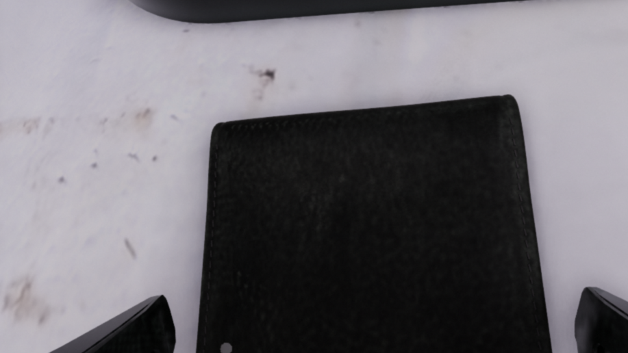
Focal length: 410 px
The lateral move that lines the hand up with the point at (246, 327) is 0.03 metres left.
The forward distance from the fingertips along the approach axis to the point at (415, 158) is 0.03 metres.
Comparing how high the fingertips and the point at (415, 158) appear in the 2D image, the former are lower.
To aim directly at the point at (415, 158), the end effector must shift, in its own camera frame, up.
